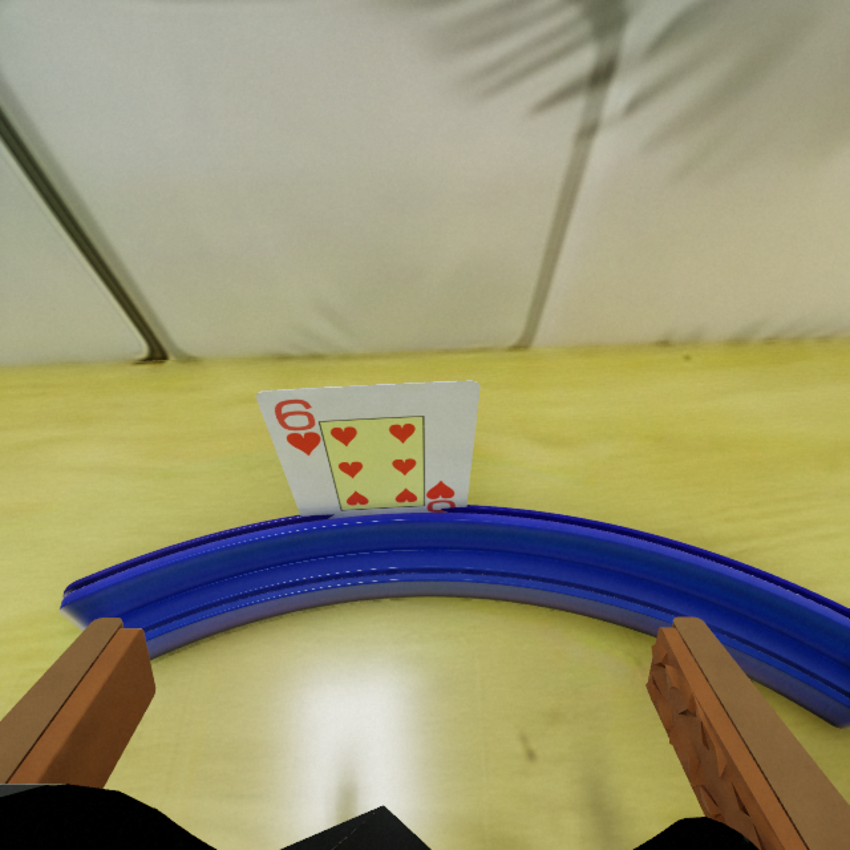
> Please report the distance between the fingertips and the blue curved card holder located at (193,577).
156 mm.
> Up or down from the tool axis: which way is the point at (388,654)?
Down.
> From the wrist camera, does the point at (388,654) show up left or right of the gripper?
Left.
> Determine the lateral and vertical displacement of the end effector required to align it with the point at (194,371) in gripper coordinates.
118 mm to the left and 19 mm down.
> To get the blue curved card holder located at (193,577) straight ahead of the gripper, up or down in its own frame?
Down.
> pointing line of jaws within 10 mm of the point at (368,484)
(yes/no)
No.
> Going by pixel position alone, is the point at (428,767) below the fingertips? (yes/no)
Yes.
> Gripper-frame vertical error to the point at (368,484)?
28 mm down.
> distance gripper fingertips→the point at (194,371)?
257 mm.
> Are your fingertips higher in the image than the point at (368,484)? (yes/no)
No.
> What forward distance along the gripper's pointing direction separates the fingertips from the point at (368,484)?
112 mm.
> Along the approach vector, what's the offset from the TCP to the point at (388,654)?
114 mm.
